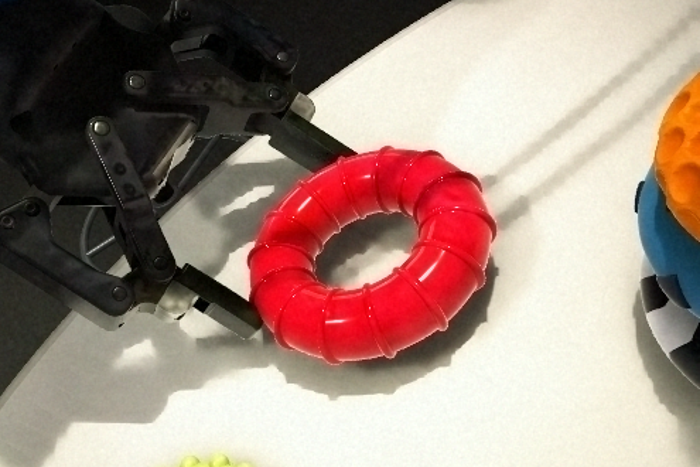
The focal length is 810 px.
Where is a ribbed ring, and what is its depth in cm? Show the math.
Location: (289, 304)
Edges: (258, 313), (481, 196)
Apparent size = √((481 − 258)² + (313 − 196)²) = 252 px
Real size ≈ 9.0 cm
Depth = focal length × real size / apparent size = 810 × 9.0 / 252 = 28.9 cm
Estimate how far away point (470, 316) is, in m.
0.287
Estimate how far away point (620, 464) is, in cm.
23.0
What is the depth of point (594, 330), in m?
0.262
